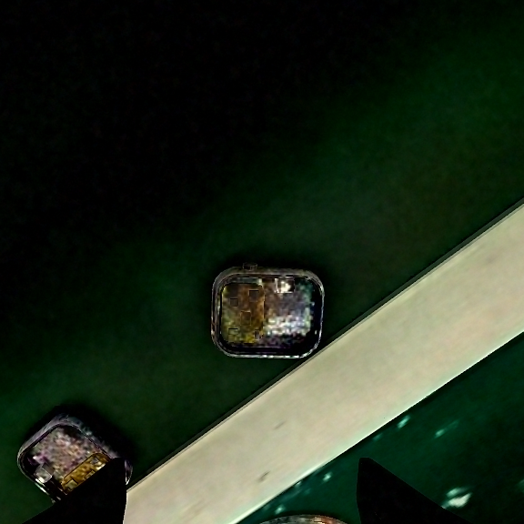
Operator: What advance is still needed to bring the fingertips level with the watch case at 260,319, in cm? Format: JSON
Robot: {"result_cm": 7.1}
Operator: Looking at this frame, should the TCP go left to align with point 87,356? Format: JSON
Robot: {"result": true}
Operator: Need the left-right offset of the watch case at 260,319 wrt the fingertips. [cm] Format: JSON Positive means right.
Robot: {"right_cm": 1.0}
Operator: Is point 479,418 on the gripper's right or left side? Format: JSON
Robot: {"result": "right"}
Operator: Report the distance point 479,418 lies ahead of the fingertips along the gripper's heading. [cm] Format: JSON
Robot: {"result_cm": 7.6}
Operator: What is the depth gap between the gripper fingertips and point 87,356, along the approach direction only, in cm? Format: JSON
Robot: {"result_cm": 7.8}
